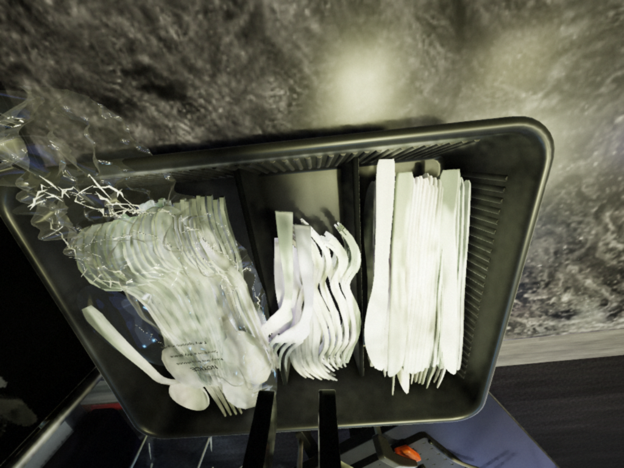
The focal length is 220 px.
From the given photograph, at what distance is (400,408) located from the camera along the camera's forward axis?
205 millimetres

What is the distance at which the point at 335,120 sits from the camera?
17.4cm

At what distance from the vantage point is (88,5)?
0.489 feet

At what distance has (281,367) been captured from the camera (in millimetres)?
220

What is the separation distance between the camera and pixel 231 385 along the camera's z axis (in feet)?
0.621

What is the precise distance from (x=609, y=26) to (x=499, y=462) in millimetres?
705

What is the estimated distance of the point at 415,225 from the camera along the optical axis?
168 millimetres

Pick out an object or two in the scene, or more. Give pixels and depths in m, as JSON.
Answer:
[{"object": "fork", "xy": [301, 242], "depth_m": 0.148}, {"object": "white knife", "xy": [376, 353], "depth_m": 0.192}, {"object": "white spoon", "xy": [191, 397], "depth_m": 0.215}, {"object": "white plastic utensils", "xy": [198, 281], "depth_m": 0.143}]

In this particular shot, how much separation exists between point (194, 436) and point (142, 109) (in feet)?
0.928

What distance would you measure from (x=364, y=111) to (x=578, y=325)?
333 mm

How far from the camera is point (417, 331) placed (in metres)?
0.188

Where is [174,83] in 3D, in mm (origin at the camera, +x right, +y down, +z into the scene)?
(-102, -112, 165)

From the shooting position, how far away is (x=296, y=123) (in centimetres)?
17.5

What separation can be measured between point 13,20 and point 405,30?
268 mm

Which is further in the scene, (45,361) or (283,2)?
(45,361)

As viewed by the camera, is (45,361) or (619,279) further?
(619,279)

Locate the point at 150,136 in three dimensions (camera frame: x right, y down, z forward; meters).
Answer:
(-0.129, -0.078, 0.178)

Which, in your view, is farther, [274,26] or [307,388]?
[307,388]
